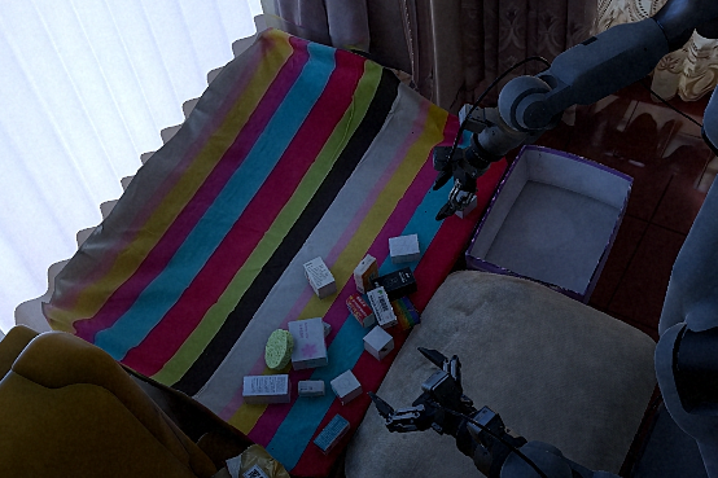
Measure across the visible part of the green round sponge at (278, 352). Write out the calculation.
Actual size ≈ 7.6 cm
Edge pixels: (276, 369), (282, 329)
Apparent size = √((282 − 276)² + (369 − 329)²) = 40 px
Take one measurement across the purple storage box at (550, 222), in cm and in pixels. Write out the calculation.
Actual size ≈ 25.7 cm
Edge pixels: (492, 200), (611, 246)
Apparent size = √((611 − 492)² + (246 − 200)²) = 128 px
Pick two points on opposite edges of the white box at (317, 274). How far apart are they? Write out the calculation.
Actual size ≈ 8.0 cm
Edge pixels: (309, 261), (330, 295)
Apparent size = √((330 − 309)² + (295 − 261)²) = 40 px
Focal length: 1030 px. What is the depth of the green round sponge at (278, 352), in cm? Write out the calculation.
Distance from the camera = focal length × actual size / apparent size = 1030 × 7.6 / 40 = 195.7 cm
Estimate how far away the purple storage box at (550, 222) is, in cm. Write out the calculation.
Distance from the camera = focal length × actual size / apparent size = 1030 × 25.7 / 128 = 206.8 cm
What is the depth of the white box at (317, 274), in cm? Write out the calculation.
Distance from the camera = focal length × actual size / apparent size = 1030 × 8.0 / 40 = 206.0 cm
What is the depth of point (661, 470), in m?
2.098
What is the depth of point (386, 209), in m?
2.173
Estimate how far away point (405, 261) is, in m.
2.086
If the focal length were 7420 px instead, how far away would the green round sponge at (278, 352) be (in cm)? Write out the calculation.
Distance from the camera = focal length × actual size / apparent size = 7420 × 7.6 / 40 = 1409.8 cm
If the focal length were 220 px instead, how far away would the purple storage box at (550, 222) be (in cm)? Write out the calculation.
Distance from the camera = focal length × actual size / apparent size = 220 × 25.7 / 128 = 44.2 cm
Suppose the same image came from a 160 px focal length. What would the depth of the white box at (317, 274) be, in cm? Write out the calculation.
Distance from the camera = focal length × actual size / apparent size = 160 × 8.0 / 40 = 32.0 cm
